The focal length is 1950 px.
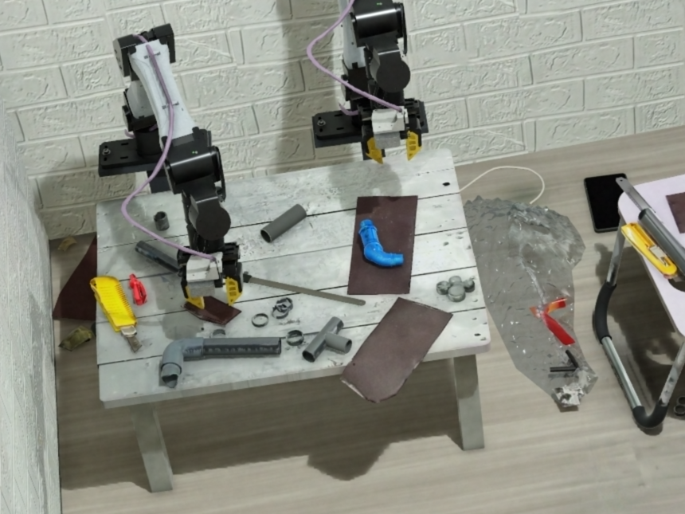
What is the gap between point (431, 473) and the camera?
3.373 m

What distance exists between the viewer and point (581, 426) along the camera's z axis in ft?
11.199

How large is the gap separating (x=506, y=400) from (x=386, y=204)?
41.3 centimetres

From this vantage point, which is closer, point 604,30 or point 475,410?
point 475,410

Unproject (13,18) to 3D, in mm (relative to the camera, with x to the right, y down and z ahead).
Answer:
(-606, -439, 3599)

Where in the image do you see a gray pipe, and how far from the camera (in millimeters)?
(272,345), 3171 millimeters

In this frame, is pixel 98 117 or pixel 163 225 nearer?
pixel 163 225

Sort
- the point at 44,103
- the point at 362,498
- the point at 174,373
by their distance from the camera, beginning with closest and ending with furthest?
the point at 174,373, the point at 362,498, the point at 44,103

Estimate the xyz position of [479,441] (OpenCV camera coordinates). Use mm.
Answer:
(238, 320, 3387)

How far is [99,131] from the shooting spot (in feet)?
12.452

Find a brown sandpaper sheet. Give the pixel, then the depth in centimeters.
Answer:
(399, 329), 320.0 centimeters

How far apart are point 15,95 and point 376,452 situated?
98.4cm

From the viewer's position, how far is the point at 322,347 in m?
3.169

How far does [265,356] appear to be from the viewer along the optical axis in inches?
125.62

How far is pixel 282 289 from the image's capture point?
10.844ft

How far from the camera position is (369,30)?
3174 millimetres

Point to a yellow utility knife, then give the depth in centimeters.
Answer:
(666, 268), 327.1 centimeters

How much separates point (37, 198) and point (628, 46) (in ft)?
3.974

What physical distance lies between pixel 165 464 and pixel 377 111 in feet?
2.351

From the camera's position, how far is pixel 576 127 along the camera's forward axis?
3956mm
